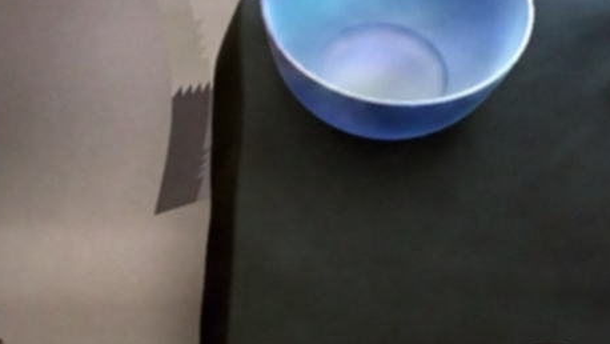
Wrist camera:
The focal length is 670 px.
Any idea how far the blue bowl at column 394, row 28 is from the point at column 398, row 171? I need it in centimetres. Answer: 10.5
How far are the point at column 526, row 182 and the point at column 279, row 155 from each other? I need it in centimetres. Answer: 15.0
How far into the scene is the point at column 338, row 12, counting from the camera? I need it in centimetres. Answer: 45.7
Camera-to-blue bowl at column 394, row 28 range? I need it in centimetres. Answer: 46.4
What's the depth of the point at column 240, row 26 in this frame? I need it in centimetres. Answer: 47.5
Tell me the distance from the camera to the point at column 233, row 79. I need it in centimetres. Answer: 46.5
